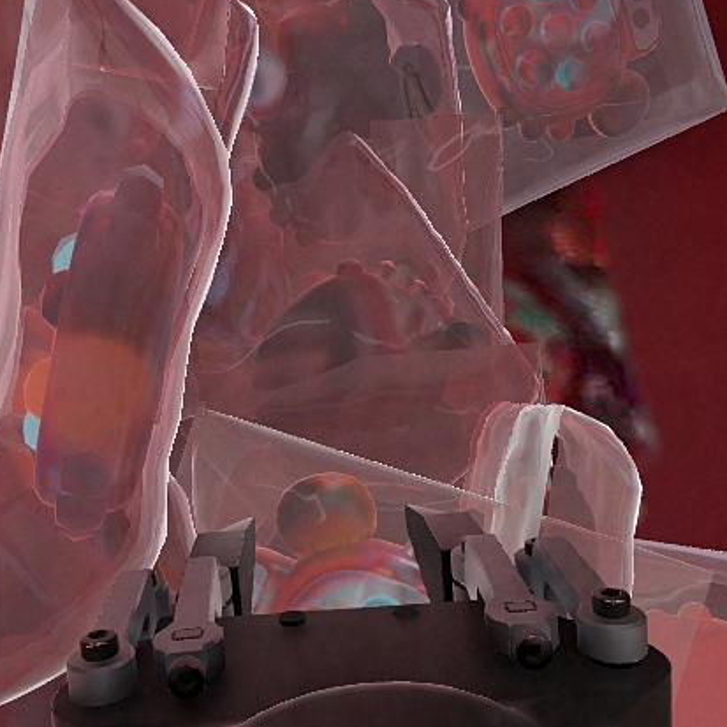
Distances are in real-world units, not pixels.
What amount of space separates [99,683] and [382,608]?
0.052 m

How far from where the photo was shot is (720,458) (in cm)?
37.2

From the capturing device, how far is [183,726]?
0.346ft

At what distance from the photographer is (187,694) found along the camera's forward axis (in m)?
0.112

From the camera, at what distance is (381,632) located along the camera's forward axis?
132mm

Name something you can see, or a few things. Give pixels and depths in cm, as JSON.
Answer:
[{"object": "bagged red crab toy", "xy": [550, 36], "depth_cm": 36.5}]

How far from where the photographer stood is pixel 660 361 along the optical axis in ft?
1.291

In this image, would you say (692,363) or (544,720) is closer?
(544,720)

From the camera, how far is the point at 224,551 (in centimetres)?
18.2

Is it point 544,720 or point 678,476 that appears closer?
point 544,720

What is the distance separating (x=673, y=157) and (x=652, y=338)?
99 millimetres

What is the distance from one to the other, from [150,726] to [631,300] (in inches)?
13.76

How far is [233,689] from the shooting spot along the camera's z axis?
11.5 cm

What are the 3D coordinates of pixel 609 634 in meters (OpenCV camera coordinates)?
(0.036, 0.039, 0.117)

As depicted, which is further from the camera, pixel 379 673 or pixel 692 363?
pixel 692 363

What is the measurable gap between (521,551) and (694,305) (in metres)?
0.282

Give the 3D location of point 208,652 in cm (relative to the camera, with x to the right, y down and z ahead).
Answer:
(-2.3, 4.3, 11.7)

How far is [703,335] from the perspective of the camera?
40.3cm
